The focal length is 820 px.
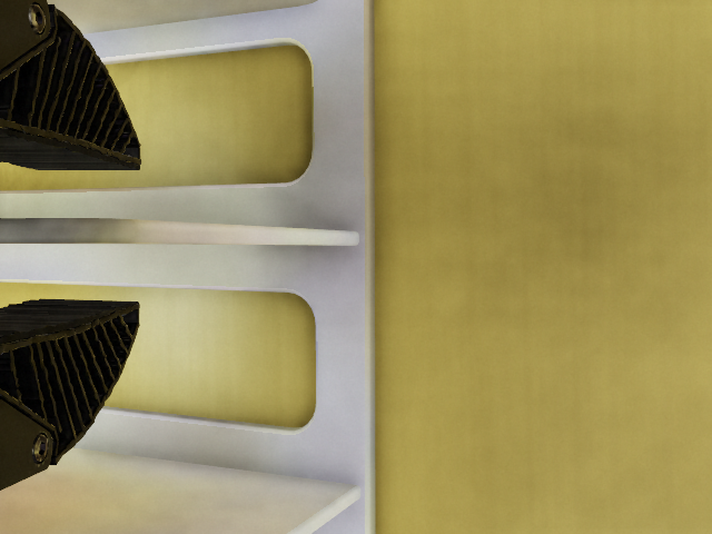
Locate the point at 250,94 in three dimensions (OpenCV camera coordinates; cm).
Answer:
(-3.8, -6.2, 29.7)

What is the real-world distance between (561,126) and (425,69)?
4.9 cm

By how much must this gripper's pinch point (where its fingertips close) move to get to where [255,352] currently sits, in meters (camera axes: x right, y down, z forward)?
(0.026, 0.038, 0.105)

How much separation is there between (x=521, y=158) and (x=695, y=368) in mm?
81

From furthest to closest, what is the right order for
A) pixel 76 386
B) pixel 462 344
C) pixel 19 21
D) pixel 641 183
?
pixel 462 344
pixel 641 183
pixel 76 386
pixel 19 21

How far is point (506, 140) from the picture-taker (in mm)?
258

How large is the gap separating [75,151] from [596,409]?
0.17m

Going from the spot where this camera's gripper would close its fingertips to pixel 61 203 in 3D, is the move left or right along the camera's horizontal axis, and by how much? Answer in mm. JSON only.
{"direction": "left", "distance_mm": 54}

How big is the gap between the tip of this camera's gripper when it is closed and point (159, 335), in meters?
0.13

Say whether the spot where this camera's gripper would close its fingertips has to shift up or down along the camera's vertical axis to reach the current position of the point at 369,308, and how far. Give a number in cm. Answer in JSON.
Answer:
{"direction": "down", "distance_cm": 2.1}

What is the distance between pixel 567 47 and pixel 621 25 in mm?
16

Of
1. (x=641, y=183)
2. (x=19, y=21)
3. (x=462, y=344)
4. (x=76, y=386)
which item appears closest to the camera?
(x=19, y=21)

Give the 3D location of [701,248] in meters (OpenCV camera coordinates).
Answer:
(0.099, -0.005, 0.235)

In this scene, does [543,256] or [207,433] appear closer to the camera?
[543,256]

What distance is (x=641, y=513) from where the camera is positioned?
0.801 feet

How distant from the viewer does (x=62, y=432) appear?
0.16m

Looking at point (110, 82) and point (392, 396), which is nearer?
point (110, 82)

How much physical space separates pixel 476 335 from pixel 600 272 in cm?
4.4

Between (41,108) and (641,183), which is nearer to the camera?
(41,108)

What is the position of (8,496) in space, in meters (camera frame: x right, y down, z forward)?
(-0.112, 0.074, 0.265)

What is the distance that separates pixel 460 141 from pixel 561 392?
0.09 metres

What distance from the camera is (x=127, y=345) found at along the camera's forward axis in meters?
0.19

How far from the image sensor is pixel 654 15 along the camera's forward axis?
0.781 ft

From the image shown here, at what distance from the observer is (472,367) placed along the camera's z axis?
0.27m

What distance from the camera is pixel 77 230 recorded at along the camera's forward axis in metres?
0.16

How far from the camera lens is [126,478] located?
0.936 ft

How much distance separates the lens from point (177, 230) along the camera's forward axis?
0.601 ft
